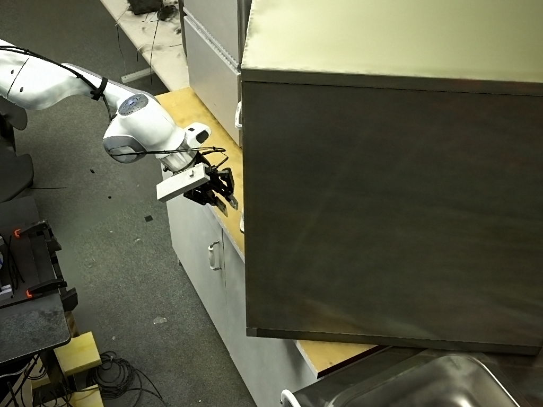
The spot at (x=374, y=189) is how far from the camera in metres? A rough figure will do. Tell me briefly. Roughly 1.3m.
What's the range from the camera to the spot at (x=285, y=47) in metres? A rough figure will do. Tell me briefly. Somewhere near 1.1m.
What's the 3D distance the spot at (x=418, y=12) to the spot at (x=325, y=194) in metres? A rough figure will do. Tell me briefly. Roughly 0.4m in a straight line.
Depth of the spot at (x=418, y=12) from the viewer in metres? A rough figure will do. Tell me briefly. Roughly 1.2m.
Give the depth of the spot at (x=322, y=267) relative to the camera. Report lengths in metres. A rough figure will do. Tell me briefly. I'd estimate 1.4m.
